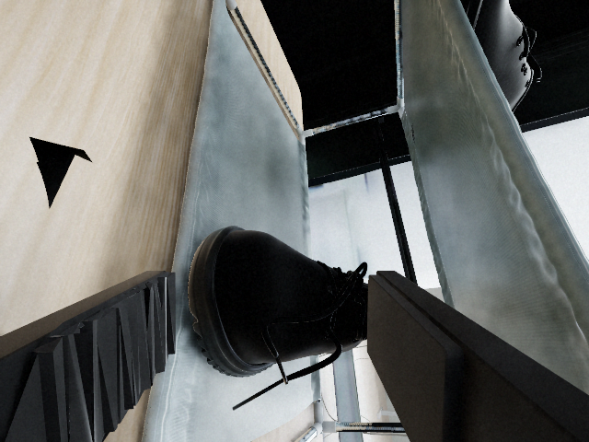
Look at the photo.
Query: distance from camera to the spot at (443, 82)? (Unit: inches)
Result: 8.1 in from the camera.
Query: How long would a straight line from the spot at (562, 111) to the spot at (241, 307) be? (Unit: inches)
Result: approx 62.3 in
Query: Distance from camera: which is greater, the spot at (562, 111) or the spot at (526, 273)?
Result: The farther one is the spot at (562, 111).
Query: Estimate the distance from the camera to the black shoe at (276, 312). (Unit: inches)
Result: 6.0 in from the camera.
Query: Which sits further from the lens, the spot at (235, 105) or the spot at (127, 428)?
Result: The spot at (235, 105) sits farther back.
Query: Can you tell how far the spot at (241, 307) is from the camera? (Unit: inches)
Result: About 5.4 in from the camera.
Query: What depth does the camera see the spot at (317, 106) at? (Unit: inches)
Result: Estimated at 67.7 in.
Query: What is the true 3D distance from the spot at (317, 106) to the black shoe at (276, 312)? (Unit: inches)
Result: 69.5 in or so.
